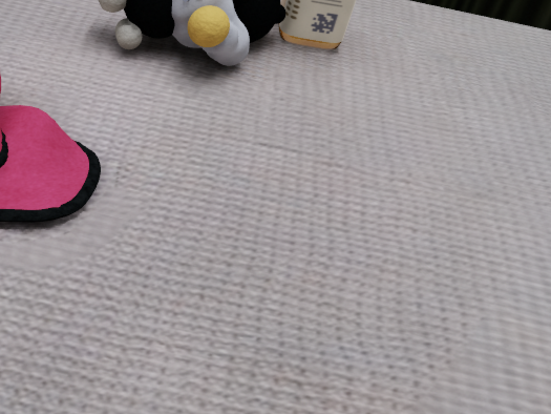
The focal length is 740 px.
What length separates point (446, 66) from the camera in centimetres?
72.1

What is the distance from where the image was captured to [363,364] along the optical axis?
1.364ft

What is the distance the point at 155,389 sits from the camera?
0.37 meters

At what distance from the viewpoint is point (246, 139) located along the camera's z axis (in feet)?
1.82

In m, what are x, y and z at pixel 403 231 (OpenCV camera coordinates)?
(0.085, 0.016, 0.514)

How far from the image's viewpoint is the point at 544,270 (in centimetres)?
52.0

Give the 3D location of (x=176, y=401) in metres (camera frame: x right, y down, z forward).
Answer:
(-0.049, 0.097, 0.366)

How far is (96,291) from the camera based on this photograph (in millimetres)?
407

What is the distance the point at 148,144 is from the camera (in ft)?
1.71

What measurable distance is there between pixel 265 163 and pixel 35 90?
0.18 m

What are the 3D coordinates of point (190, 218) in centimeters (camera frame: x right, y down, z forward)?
(-5.5, 0.7, 47.1)

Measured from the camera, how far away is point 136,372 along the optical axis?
37.3cm

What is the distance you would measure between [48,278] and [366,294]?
0.19 metres

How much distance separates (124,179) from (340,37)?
0.28 meters

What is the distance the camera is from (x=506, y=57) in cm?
76.7
